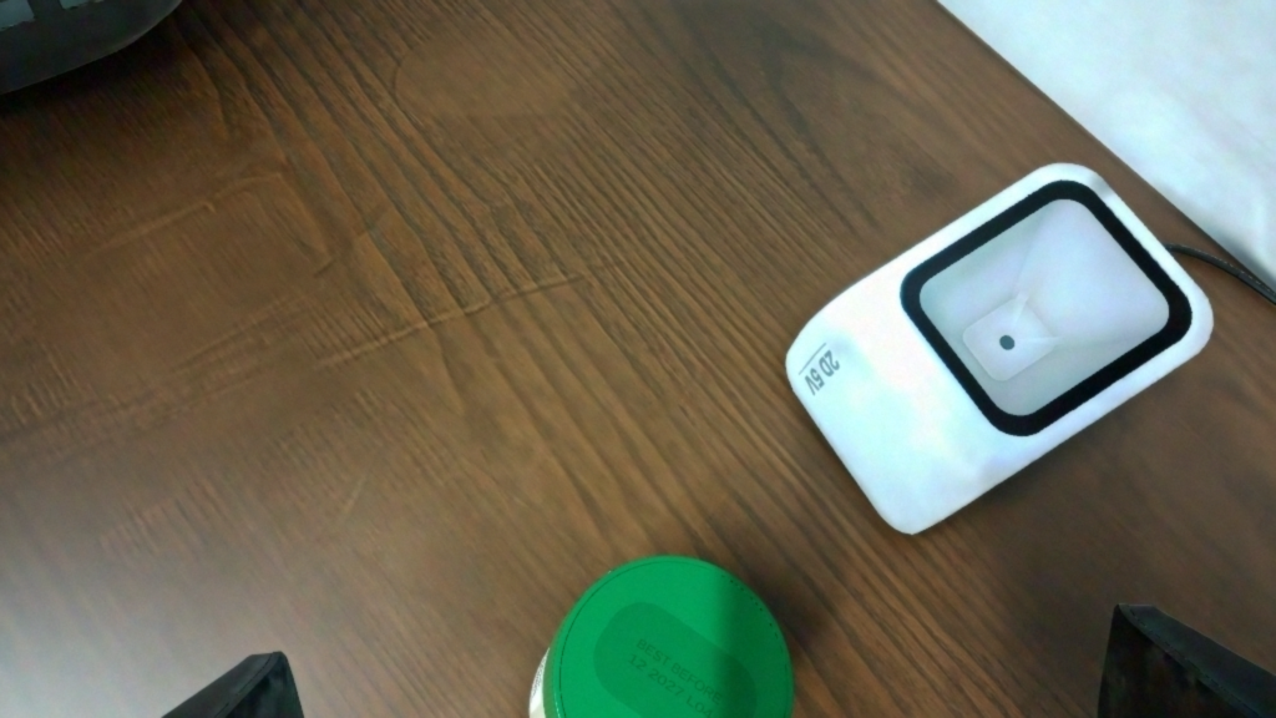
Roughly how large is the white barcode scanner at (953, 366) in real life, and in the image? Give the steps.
Real size ≈ 14.0 cm
Opposite edges: (831, 446), (1153, 236)
Apparent size = √((1153 - 831)² + (446 - 236)²) = 384 px
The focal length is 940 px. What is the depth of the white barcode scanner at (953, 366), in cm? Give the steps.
Depth = focal length · real size / apparent size = 940 · 14.0 / 384 = 34.3 cm
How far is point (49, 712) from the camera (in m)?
0.297
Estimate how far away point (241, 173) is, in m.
0.395
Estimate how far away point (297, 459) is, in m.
0.346
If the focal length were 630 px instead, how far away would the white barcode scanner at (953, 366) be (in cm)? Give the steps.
Depth = focal length · real size / apparent size = 630 · 14.0 / 384 = 23.0 cm
